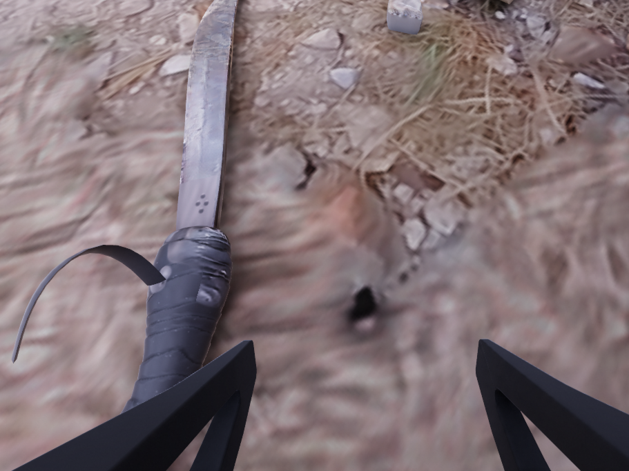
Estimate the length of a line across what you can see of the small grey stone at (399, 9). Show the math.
Physical size ≈ 3.2 cm
Edge pixels: (387, 7), (422, 13)
Size in pixels = √((422 - 387)² + (13 - 7)²) = 36 px
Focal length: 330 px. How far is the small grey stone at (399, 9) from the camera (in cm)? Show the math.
Depth = focal length · physical size / size in pixels = 330 · 3.2 / 36 = 29.3 cm
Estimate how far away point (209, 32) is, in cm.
30.3
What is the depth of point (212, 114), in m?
0.254
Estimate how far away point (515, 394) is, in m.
0.083
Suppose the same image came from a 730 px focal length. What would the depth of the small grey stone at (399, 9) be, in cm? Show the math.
Depth = focal length · physical size / size in pixels = 730 · 3.2 / 36 = 64.9 cm
